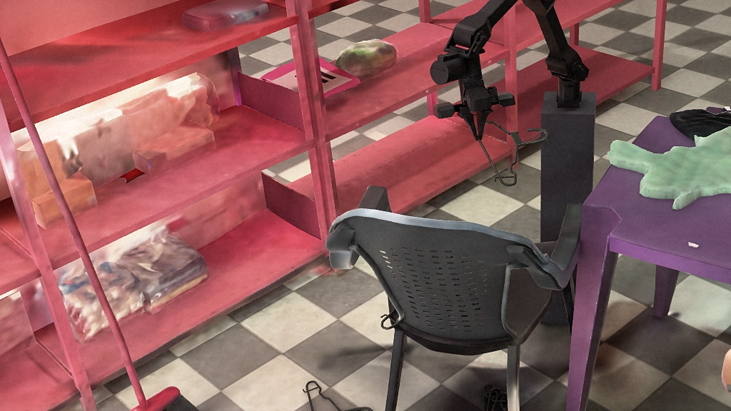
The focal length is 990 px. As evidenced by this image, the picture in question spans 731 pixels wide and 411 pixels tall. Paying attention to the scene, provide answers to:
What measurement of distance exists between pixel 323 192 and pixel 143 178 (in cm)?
57.2

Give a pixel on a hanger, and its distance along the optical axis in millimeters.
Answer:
(517, 142), 2326 millimeters

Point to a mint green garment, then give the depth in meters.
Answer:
(707,178), 2.233 meters

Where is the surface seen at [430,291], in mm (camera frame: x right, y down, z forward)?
(144, 190, 2171)

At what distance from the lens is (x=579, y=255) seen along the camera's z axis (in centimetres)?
227.1

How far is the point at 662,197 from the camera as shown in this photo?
2210 mm

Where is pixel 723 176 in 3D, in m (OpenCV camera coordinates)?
(0.814, -0.066, 2.240)

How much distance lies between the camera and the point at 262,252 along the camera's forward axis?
10.819 feet

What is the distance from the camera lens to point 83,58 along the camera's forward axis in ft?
8.85

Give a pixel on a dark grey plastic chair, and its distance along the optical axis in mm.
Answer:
[526,280], 2480 mm

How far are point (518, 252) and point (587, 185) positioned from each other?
0.80m

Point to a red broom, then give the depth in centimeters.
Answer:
(168, 400), 267.4 centimeters

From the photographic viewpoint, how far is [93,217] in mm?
2760

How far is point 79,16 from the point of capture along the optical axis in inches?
113.05

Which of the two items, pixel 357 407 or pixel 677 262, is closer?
pixel 677 262

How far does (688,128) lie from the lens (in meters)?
2.46

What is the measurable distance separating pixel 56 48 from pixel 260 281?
0.95 metres

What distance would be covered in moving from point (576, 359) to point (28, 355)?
1614 mm

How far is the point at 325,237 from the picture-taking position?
3243mm

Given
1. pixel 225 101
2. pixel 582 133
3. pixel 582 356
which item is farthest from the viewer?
pixel 225 101

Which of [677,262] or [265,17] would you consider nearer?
[677,262]
